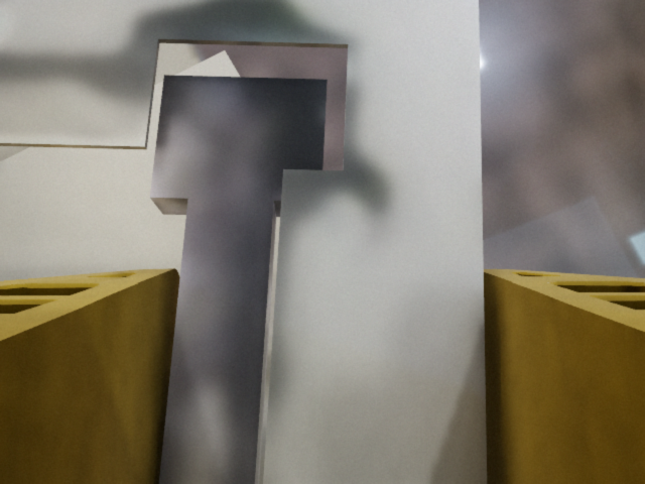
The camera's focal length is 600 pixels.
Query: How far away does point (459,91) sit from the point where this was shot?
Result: Its depth is about 8.3 cm.
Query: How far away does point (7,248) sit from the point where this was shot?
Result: Its depth is about 14.6 cm.
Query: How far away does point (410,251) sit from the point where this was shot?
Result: Its depth is about 7.7 cm.
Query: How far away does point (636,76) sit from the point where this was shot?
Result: Its depth is about 17.3 cm.
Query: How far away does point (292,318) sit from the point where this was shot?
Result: Its depth is about 7.4 cm.
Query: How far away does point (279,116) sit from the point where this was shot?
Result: Its depth is about 8.6 cm.
